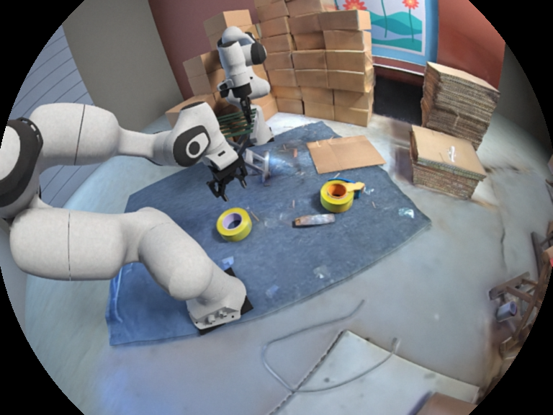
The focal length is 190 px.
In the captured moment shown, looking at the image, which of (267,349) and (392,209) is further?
(392,209)

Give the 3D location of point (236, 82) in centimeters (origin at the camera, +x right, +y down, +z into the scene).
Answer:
(-14.4, -45.1, 59.4)

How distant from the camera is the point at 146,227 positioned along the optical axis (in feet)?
0.995

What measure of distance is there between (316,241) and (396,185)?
472mm

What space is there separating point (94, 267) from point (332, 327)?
23.14 inches

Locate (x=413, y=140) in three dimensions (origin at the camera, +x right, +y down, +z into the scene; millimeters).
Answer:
(687, -334, 768)

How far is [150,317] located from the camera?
56.4 cm

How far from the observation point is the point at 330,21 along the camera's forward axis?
0.715m

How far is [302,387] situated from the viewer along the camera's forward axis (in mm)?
369

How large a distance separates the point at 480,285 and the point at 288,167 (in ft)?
3.408

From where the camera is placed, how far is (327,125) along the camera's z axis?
121.9cm

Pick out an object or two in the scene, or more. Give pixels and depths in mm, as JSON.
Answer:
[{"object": "flat cardboard sheet", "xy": [351, 149], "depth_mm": 968}, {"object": "yellow tape roll", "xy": [225, 222], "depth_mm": 762}]

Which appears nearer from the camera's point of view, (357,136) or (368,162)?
(368,162)

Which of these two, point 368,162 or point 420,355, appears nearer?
point 420,355

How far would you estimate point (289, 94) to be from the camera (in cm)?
130.0

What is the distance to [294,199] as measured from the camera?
824mm

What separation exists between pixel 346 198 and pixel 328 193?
7.2cm

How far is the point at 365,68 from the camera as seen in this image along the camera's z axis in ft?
2.730
